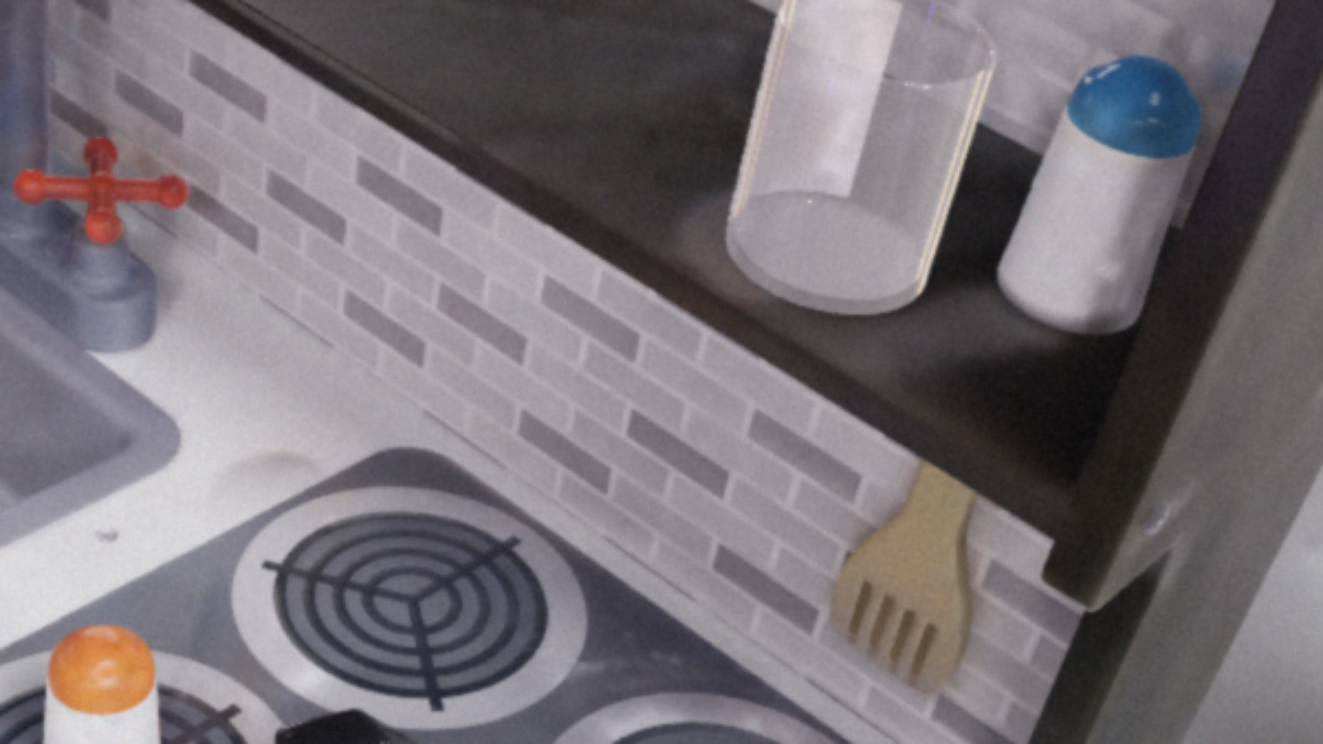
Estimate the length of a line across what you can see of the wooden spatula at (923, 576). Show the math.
Physical size ≈ 3.8 cm
Opposite edges: (867, 538), (972, 609)
Apparent size = √((972 − 867)² + (609 − 538)²) = 127 px
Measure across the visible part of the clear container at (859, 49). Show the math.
Physical size ≈ 4.7 cm
Opposite edges: (753, 118), (959, 177)
Apparent size = √((959 − 753)² + (177 − 118)²) = 214 px
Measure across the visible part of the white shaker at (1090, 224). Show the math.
Physical size ≈ 4.4 cm
Opposite edges: (1056, 327), (1115, 149)
Apparent size = √((1115 − 1056)² + (327 − 149)²) = 188 px
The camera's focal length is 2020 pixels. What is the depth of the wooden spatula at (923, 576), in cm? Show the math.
Distance from the camera = focal length × physical size / apparent size = 2020 × 3.8 / 127 = 60.4 cm
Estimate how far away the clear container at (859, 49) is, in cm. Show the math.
Distance from the camera = focal length × physical size / apparent size = 2020 × 4.7 / 214 = 44.4 cm
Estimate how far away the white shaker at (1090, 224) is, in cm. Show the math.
Distance from the camera = focal length × physical size / apparent size = 2020 × 4.4 / 188 = 47.3 cm
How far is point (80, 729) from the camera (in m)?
0.55
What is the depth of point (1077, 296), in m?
0.46
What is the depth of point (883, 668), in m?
0.64
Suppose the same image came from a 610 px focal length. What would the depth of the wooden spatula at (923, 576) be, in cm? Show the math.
Distance from the camera = focal length × physical size / apparent size = 610 × 3.8 / 127 = 18.3 cm
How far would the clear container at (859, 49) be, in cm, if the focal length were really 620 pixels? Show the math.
Distance from the camera = focal length × physical size / apparent size = 620 × 4.7 / 214 = 13.6 cm
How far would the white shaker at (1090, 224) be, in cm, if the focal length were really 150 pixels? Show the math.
Distance from the camera = focal length × physical size / apparent size = 150 × 4.4 / 188 = 3.5 cm
